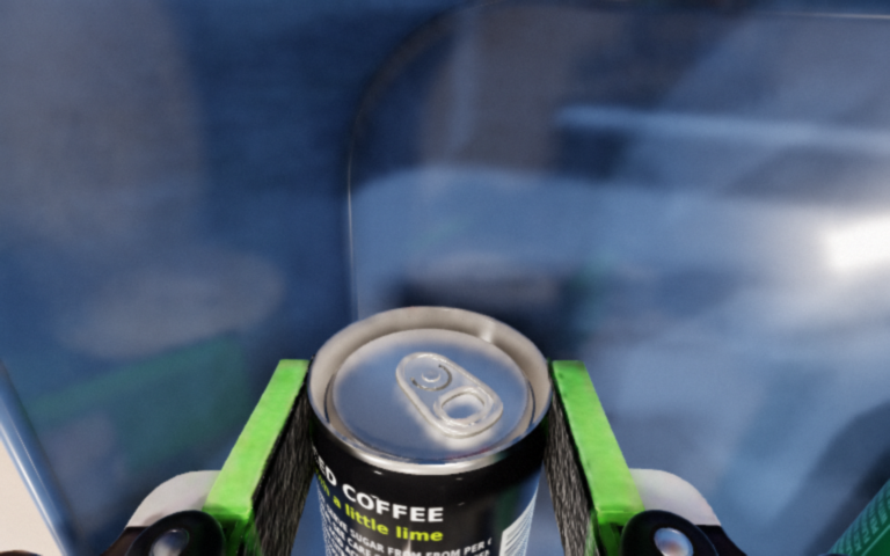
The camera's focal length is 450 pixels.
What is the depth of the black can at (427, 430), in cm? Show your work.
Real size ≈ 4.7 cm
Endpoints: (309, 430), (548, 430)
Size in the image = 548 − 309 = 239 px
Depth = focal length × real size / size in the image = 450 × 4.7 / 239 = 8.8 cm
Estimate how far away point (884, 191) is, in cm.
8.4
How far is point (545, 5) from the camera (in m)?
0.09
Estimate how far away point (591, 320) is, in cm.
11.2
